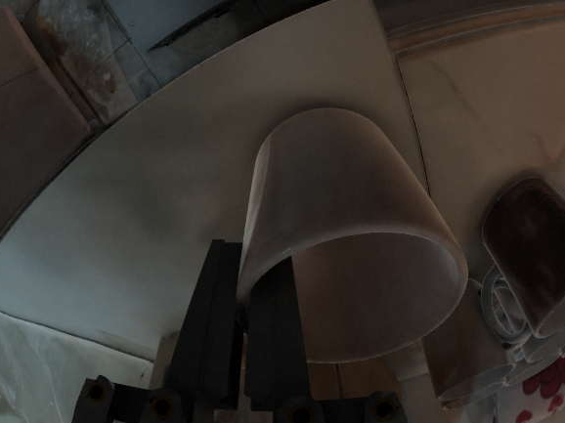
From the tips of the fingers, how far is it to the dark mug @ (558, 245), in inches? 7.1 inches
